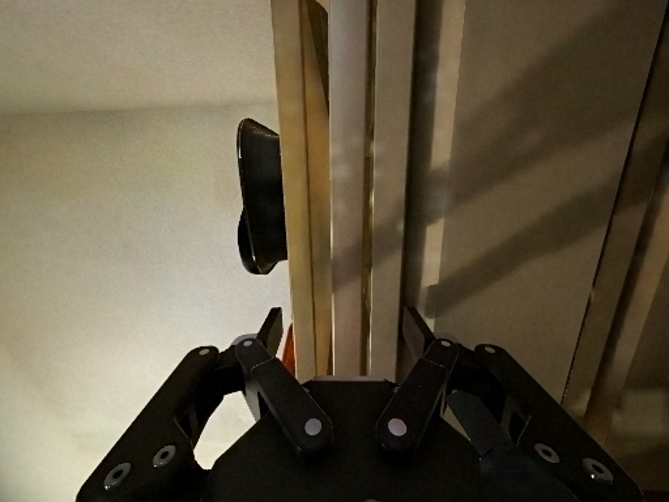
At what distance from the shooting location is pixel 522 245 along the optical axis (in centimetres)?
14.2

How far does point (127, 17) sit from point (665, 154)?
0.576 metres

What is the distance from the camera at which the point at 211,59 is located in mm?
408

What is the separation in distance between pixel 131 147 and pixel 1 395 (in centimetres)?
133.3

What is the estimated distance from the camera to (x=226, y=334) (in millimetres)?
847

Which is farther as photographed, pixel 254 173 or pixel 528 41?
pixel 254 173

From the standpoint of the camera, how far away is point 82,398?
0.976m

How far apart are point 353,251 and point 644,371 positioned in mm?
228

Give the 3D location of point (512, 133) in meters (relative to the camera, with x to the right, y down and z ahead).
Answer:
(0.102, -0.067, 0.128)

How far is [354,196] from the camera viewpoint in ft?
0.465

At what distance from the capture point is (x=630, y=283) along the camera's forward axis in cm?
15.3

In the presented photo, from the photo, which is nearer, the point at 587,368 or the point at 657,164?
the point at 657,164

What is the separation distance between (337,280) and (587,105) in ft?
0.568

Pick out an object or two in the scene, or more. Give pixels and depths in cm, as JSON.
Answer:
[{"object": "wooden drawer", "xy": [348, 149], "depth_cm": 13.6}]

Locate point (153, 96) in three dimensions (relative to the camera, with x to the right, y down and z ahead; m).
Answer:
(-0.454, -0.389, 0.559)

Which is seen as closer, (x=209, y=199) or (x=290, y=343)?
(x=290, y=343)

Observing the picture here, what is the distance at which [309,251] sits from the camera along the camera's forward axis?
171 mm

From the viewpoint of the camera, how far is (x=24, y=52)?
14.82 inches
